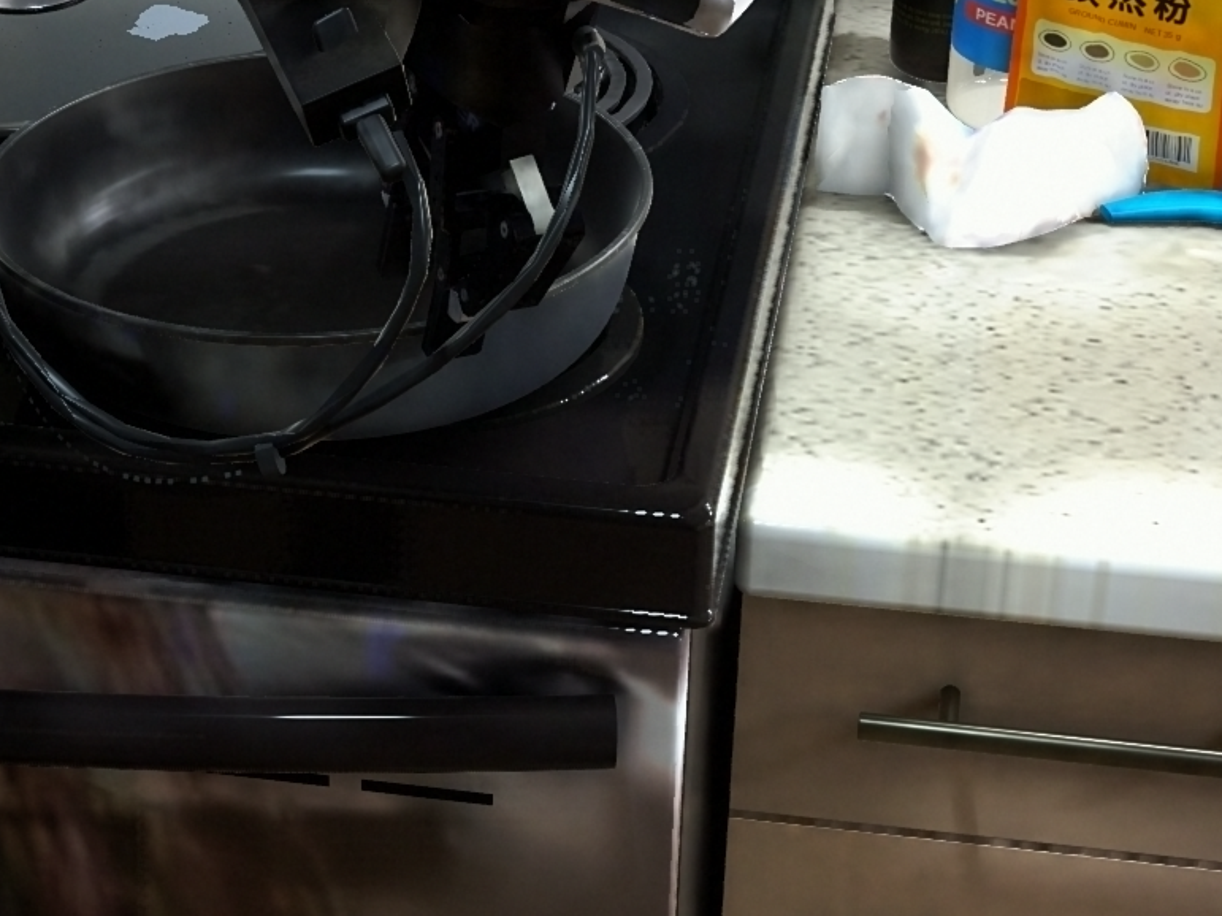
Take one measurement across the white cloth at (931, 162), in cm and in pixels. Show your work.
Actual span: about 16.1 cm
Edge pixels: (814, 154), (1145, 177)
Span in the image = sqrt((1145 - 814)^2 + (177 - 154)^2) = 332 px
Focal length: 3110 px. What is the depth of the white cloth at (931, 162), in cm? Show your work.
Depth = focal length * actual span / span in the image = 3110 * 16.1 / 332 = 150.8 cm
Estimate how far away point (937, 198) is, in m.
1.494
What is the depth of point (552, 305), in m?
1.166
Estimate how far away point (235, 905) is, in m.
1.254
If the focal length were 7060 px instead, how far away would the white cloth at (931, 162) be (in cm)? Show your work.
Depth = focal length * actual span / span in the image = 7060 * 16.1 / 332 = 342.4 cm
